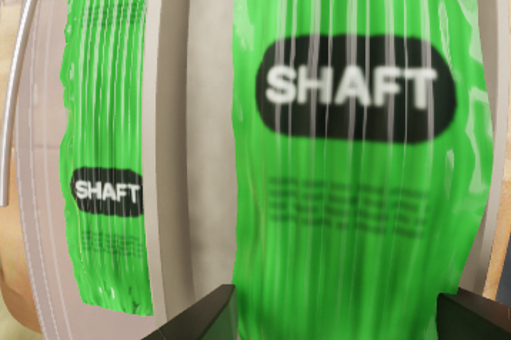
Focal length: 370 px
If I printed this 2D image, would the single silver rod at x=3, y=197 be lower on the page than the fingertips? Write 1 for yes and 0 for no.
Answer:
0
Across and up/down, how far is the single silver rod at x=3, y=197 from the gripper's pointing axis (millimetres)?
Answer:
left 174, then up 11
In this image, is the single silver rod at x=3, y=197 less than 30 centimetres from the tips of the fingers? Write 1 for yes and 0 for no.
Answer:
1
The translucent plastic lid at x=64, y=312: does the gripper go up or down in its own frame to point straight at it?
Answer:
down
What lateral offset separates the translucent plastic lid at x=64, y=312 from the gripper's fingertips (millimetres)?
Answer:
left 146
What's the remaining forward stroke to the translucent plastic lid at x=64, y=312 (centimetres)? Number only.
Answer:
7.7
